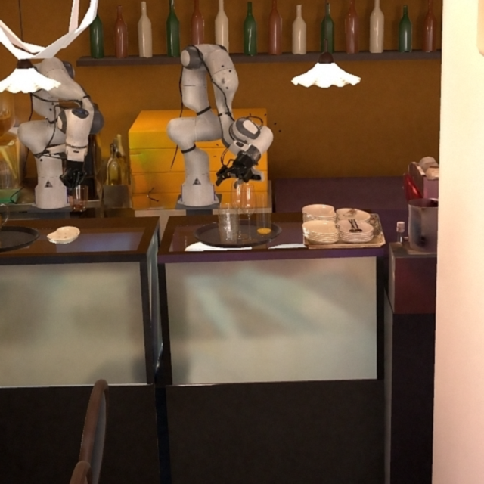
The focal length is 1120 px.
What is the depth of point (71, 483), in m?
3.06
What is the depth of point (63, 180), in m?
4.38
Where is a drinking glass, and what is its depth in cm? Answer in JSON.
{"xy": [79, 197], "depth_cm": 445.3}
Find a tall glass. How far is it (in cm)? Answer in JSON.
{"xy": [261, 200], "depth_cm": 440.7}
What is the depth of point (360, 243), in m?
4.32
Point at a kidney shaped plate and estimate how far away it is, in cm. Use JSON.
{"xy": [69, 230], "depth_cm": 460.5}
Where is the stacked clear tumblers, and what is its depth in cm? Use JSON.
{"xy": [231, 231], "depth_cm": 434.0}
